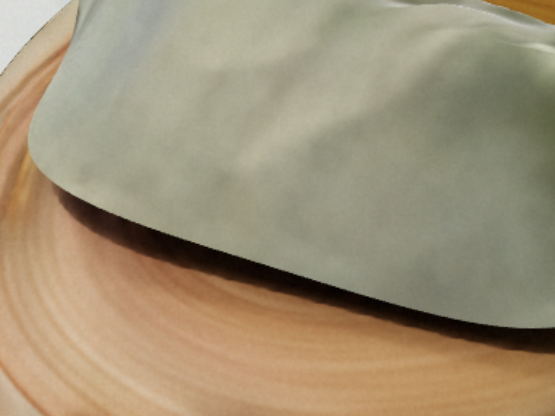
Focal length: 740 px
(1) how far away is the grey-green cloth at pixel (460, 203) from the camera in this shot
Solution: approx. 24 cm
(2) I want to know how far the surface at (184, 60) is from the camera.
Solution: approx. 26 cm
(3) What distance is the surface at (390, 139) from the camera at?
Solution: approx. 24 cm
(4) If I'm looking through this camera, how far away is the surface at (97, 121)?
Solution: approx. 27 cm
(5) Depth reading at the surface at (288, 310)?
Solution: approx. 26 cm
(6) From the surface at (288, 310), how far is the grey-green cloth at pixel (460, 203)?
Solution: approx. 7 cm
